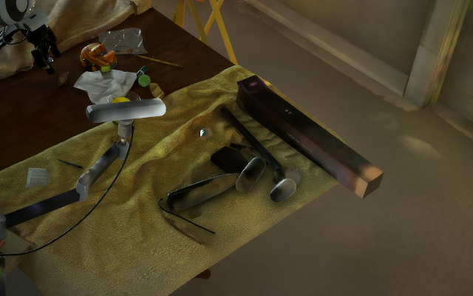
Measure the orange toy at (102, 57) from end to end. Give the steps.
Actual span: about 12.0 cm
Opposite edges: (79, 57), (116, 57)
Span in pixels = 116 - 79 = 37 px
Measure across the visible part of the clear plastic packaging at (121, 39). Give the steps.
Actual span: about 8.6 cm
Opposite edges: (120, 29), (124, 54)
Span in pixels = sqrt((124 - 120)^2 + (54 - 29)^2) = 25 px
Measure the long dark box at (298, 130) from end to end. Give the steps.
Actual span: about 55.7 cm
Opposite edges: (237, 83), (375, 189)
Span in pixels = sqrt((375 - 237)^2 + (189 - 83)^2) = 174 px
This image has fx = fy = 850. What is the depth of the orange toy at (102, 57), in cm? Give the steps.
Distance = focal length * actual span / span in pixels = 850 * 12.0 / 37 = 275.7 cm
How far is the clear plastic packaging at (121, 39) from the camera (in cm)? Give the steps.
Distance = focal length * actual span / span in pixels = 850 * 8.6 / 25 = 292.4 cm
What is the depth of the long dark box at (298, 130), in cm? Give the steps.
Distance = focal length * actual span / span in pixels = 850 * 55.7 / 174 = 272.1 cm
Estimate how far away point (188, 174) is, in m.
2.46
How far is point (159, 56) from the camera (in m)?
2.92
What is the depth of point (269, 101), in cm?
267.5
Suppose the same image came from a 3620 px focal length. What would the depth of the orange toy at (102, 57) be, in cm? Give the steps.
Distance = focal length * actual span / span in pixels = 3620 * 12.0 / 37 = 1174.1 cm
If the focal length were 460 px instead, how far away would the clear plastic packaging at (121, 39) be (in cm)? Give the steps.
Distance = focal length * actual span / span in pixels = 460 * 8.6 / 25 = 158.2 cm
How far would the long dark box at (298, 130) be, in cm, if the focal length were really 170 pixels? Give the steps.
Distance = focal length * actual span / span in pixels = 170 * 55.7 / 174 = 54.4 cm
